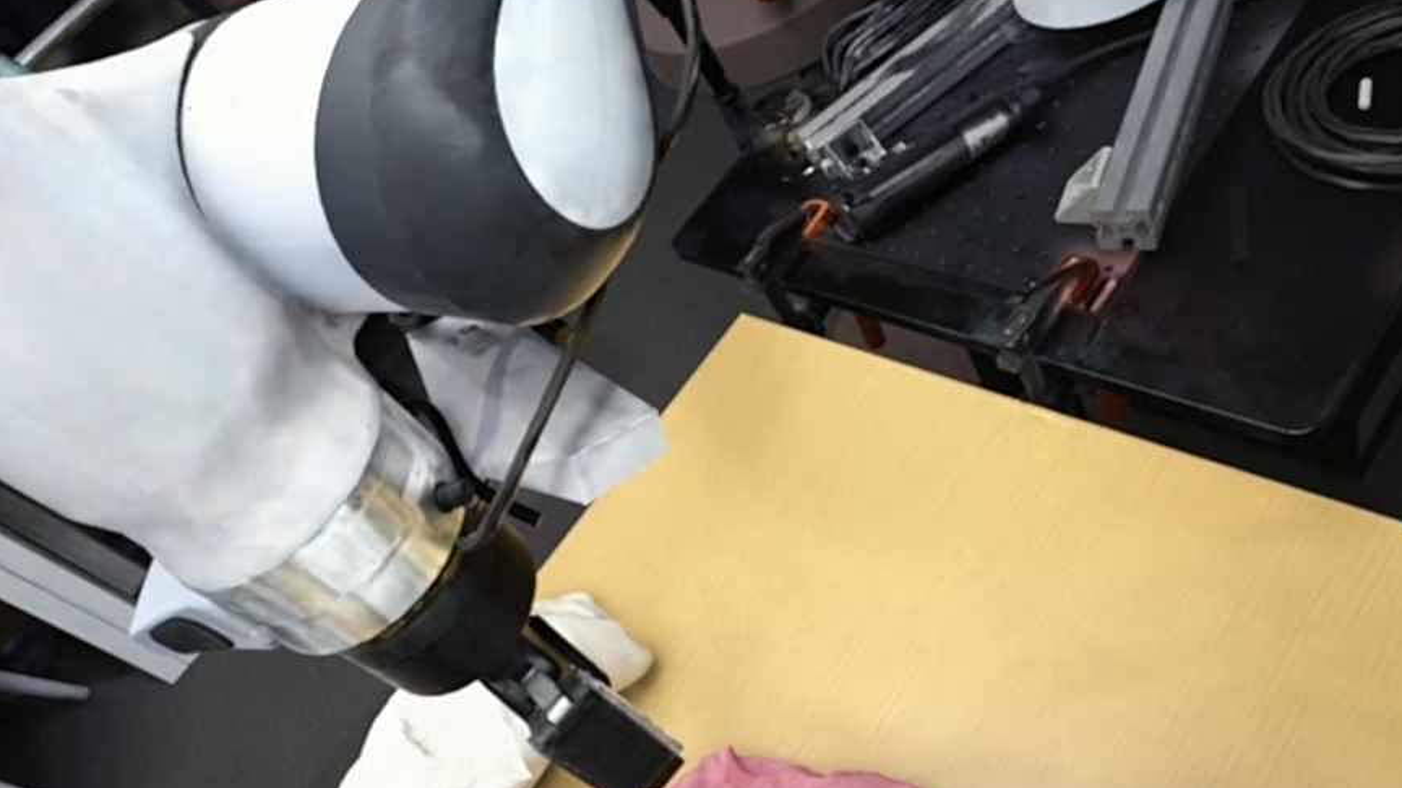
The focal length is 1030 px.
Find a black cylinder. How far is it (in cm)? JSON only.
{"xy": [868, 203], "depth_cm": 83.4}
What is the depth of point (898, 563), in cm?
68.7
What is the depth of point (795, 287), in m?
0.896
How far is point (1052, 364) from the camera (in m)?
0.725
